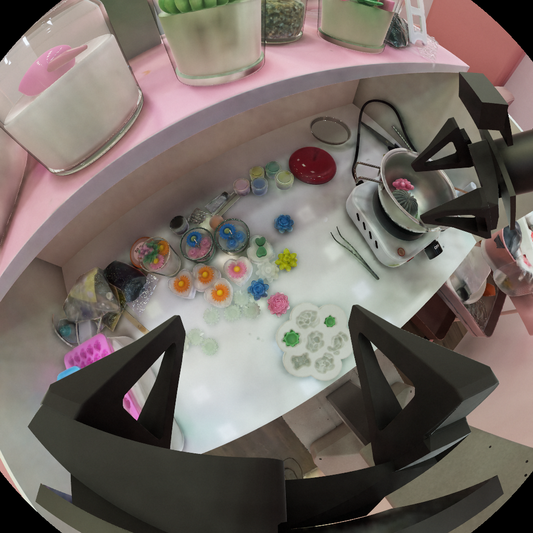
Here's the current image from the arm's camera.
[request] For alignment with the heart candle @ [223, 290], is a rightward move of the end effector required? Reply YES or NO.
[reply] NO.
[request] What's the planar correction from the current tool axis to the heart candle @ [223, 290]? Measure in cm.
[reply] Left 6.3 cm; down 12.6 cm.
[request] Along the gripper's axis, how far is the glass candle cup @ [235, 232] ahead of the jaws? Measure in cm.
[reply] Roughly 25.5 cm.
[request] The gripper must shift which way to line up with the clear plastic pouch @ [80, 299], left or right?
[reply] Left.
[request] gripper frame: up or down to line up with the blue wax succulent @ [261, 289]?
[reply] Down.
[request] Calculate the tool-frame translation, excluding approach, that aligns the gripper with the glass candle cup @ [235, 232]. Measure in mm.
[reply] Left 47 mm; down 52 mm.
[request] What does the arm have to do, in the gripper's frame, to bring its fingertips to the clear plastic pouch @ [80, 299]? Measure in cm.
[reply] Left 33.4 cm; down 13.1 cm; forward 16.8 cm.
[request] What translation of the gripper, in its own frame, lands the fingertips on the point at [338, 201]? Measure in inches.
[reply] Right 5.5 in; down 0.7 in; forward 13.0 in.
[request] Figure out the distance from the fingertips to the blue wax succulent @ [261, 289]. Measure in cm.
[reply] Roughly 24.4 cm.
